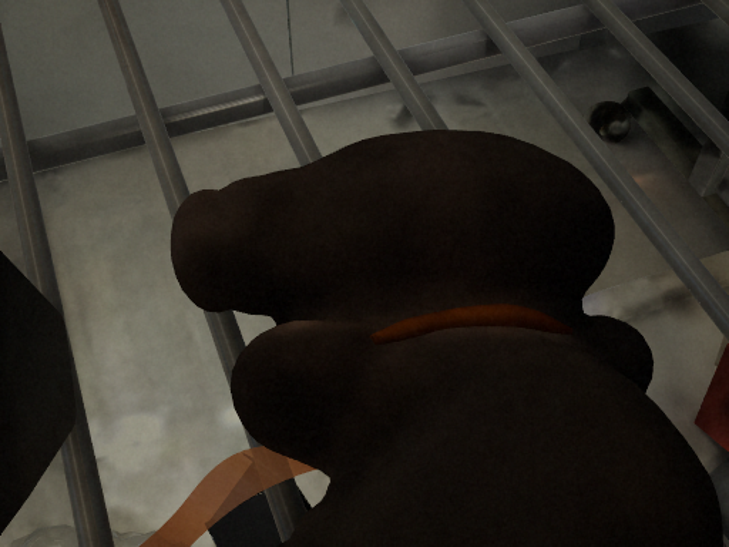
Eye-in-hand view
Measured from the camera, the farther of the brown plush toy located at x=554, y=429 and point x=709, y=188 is point x=709, y=188.
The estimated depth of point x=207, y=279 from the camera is 8.8 cm.
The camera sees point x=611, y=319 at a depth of 9.4 cm.
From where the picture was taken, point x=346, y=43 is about 112.5 cm away.
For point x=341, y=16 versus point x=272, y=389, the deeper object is point x=341, y=16.
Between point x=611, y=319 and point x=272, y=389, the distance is 3.9 cm.
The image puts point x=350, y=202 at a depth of 8.6 cm.
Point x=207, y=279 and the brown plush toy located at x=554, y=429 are 3.8 cm apart.
